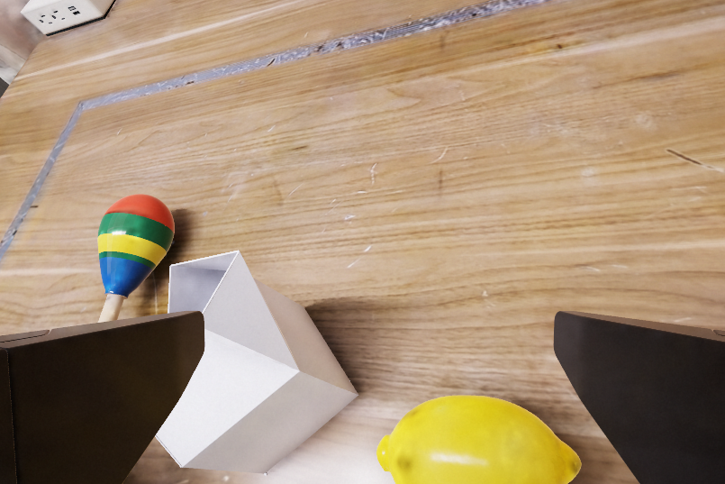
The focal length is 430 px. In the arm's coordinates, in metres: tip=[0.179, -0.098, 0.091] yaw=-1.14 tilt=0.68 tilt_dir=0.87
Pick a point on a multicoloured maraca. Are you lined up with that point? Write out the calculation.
Multicoloured maraca: at (144, 239)
Spot straight below the gripper: (461, 403)
Gap right in the image ≈ -0.247 m
Gap up in the image ≈ 0.138 m
Image right, in the arm's axes = (cos(yaw), sin(yaw)) = (cos(-1.14), sin(-1.14)) = (0.418, -0.909)
Image up, in the arm's axes = (-sin(yaw), cos(yaw)) = (0.909, 0.418)
Move = gap right × image right + gap up × image up = -0.247 × (0.418, -0.909) + 0.138 × (0.909, 0.418) = (0.022, 0.282) m
Target = tip + move = (0.179, -0.098) + (0.022, 0.282) = (0.201, 0.184) m
Length of the move = √(0.022² + 0.282²) = 0.283 m
Lined up (within 0.02 m)? 0.283 ≥ 0.02, so no
